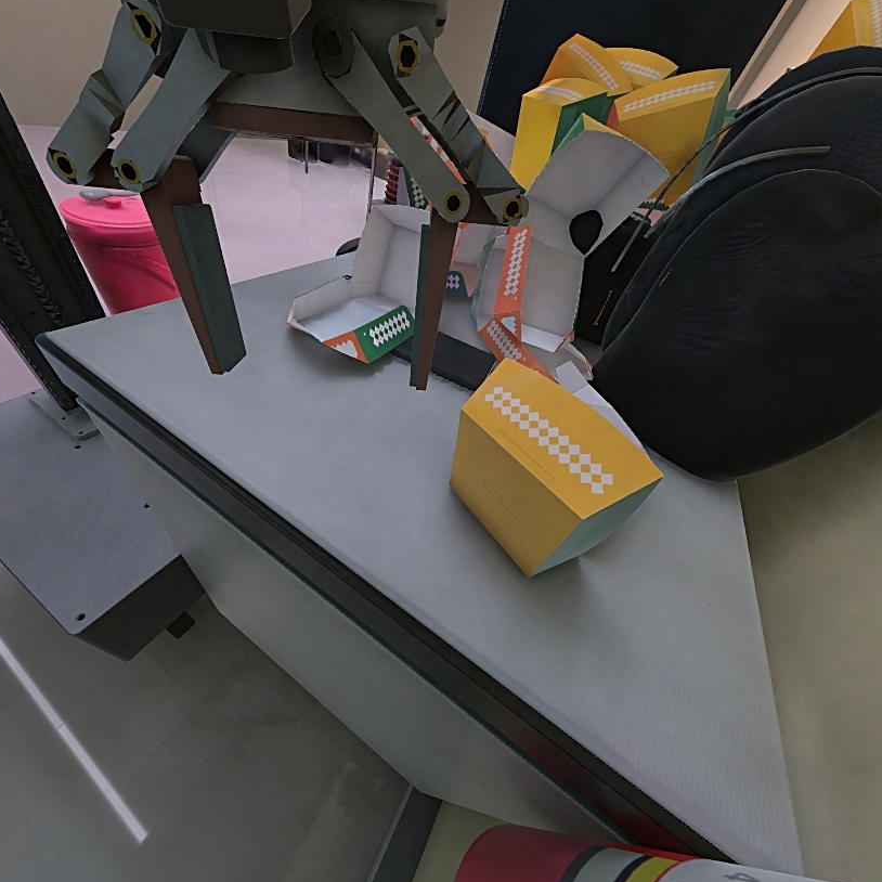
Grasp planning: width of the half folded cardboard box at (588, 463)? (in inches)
Approximately 4.5 inches
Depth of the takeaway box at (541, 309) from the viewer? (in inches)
Approximately 15.9 inches
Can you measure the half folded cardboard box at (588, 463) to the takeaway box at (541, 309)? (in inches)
Approximately 11.8 inches
